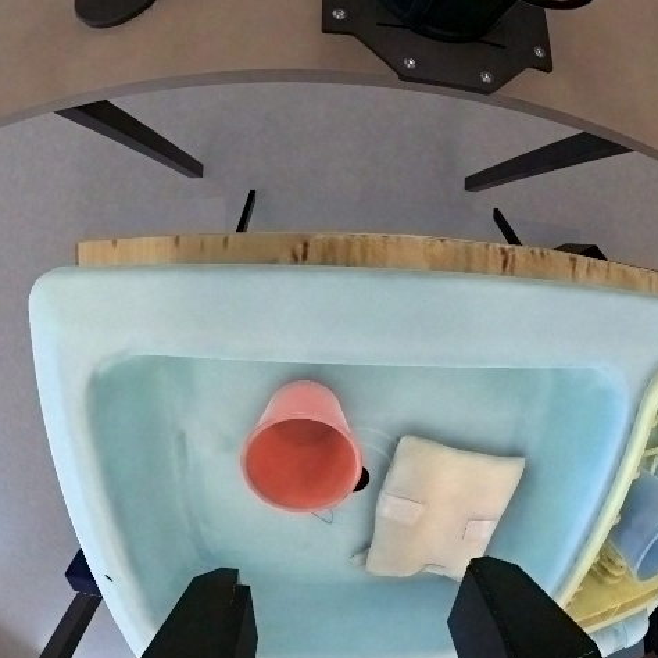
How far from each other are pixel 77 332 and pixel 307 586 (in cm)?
19.2

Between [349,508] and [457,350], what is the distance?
0.12 metres

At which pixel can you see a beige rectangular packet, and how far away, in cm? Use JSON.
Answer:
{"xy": [422, 519], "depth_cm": 16.9}

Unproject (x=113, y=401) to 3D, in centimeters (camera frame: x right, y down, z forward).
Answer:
(-8.1, 2.7, 12.5)

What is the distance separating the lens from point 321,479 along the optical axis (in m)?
0.15

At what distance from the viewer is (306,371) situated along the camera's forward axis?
171 mm

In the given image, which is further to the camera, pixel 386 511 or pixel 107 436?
pixel 386 511

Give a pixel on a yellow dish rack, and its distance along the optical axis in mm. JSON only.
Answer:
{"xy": [604, 599], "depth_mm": 152}

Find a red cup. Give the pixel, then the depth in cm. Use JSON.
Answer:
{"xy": [315, 432], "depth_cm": 17.5}

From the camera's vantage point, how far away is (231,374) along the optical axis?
170mm

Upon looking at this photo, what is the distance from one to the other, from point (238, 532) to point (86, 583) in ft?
0.41

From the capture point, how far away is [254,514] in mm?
188

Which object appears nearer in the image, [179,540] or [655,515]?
[655,515]

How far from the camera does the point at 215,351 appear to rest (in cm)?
10.8

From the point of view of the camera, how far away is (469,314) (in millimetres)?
108

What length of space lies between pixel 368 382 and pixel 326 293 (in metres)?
0.08

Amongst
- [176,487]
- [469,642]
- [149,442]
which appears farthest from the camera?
[176,487]

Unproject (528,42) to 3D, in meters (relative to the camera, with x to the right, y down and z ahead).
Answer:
(0.137, -0.193, 0.182)

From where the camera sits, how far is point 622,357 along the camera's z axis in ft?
0.38

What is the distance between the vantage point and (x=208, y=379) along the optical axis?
0.17m
